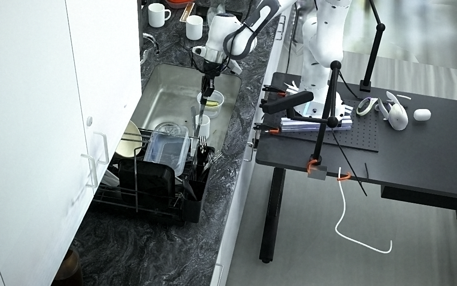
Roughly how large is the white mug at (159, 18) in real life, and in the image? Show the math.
Actual size ≈ 11.1 cm
Endpoints: (159, 3), (159, 27)
Size in pixels = 27 - 3 = 24 px
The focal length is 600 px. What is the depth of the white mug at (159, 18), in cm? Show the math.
Depth = focal length × actual size / size in pixels = 600 × 11.1 / 24 = 277.5 cm
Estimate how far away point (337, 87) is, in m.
2.805
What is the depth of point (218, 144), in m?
2.514
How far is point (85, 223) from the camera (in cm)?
200.6
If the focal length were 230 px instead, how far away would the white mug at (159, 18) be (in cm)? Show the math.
Depth = focal length × actual size / size in pixels = 230 × 11.1 / 24 = 106.4 cm
